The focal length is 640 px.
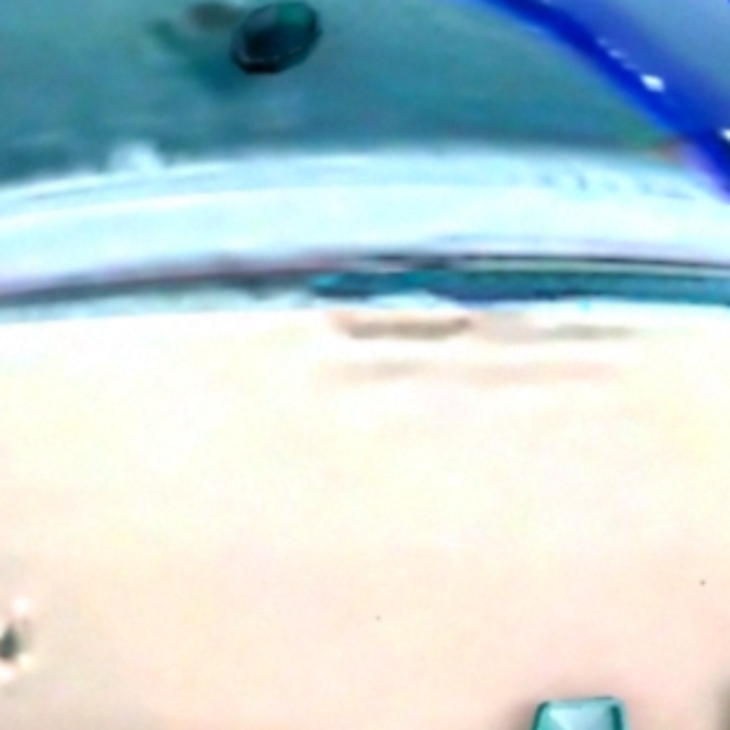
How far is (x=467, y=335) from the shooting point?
170mm

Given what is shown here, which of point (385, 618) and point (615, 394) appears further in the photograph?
point (615, 394)

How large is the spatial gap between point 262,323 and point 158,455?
0.145ft

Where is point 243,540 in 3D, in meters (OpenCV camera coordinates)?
(-0.030, 0.042, 0.148)

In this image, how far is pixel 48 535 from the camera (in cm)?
14.6

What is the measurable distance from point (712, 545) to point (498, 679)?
6.9 centimetres

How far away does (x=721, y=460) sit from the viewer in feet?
0.519

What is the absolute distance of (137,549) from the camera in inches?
5.74

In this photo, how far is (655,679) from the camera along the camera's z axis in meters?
0.136

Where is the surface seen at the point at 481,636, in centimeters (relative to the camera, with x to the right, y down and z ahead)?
(2.8, 6.5, 14.0)

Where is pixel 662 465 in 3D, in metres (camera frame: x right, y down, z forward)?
(0.080, 0.026, 0.157)

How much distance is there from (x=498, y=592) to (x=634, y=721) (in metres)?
0.051

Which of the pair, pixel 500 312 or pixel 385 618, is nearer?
pixel 385 618

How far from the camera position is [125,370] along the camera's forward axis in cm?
16.3

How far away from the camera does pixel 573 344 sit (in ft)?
0.556

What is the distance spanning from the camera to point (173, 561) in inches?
5.71

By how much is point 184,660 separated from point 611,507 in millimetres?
114

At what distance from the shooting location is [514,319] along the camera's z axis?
172 mm

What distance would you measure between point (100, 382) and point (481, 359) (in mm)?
103

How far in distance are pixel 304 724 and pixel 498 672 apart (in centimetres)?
4.8
